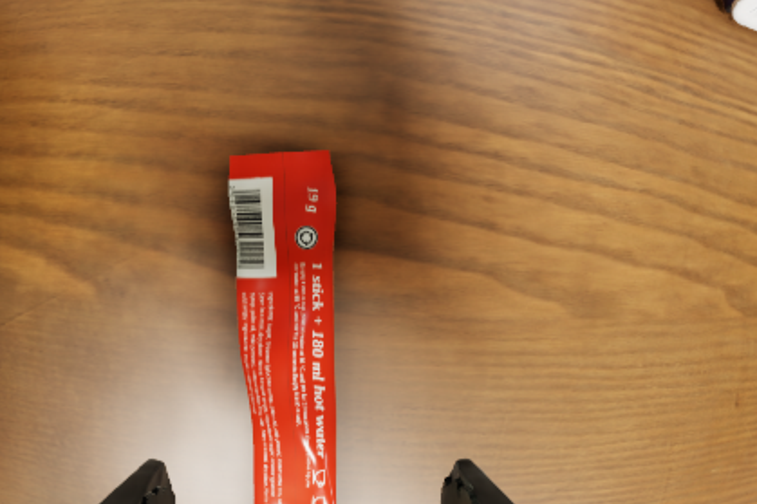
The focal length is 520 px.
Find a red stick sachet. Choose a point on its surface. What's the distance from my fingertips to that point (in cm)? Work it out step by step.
Where the fingertips would meet: at (311, 495), depth ≈ 9.0 cm
Red stick sachet: at (275, 308), depth ≈ 15.5 cm
Ahead = object depth − fingertip depth = 15.5 − 9.0 = 6.5 cm
Right of the fingertips ≈ -1.2 cm
Down from the fingertips ≈ -2.8 cm
Distance = √(ahead² + right² + down²) = √(6.5² + (-1.2)² + (-2.8)²) = 7.2 cm
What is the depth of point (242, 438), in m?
0.161
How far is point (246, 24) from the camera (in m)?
0.168
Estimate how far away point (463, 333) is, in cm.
16.4
